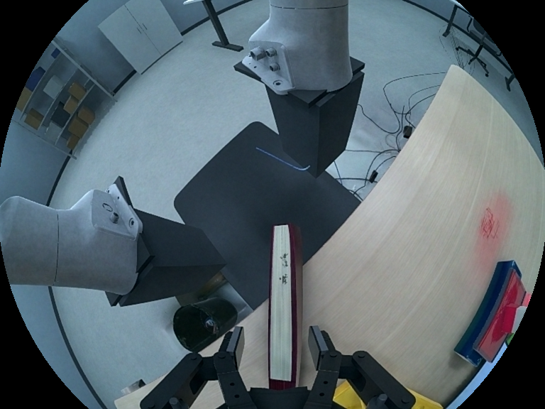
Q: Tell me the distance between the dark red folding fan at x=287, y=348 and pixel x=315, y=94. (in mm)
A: 344
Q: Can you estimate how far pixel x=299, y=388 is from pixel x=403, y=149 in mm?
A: 290
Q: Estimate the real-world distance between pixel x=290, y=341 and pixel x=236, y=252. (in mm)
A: 618
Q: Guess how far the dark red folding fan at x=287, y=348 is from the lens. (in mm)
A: 163
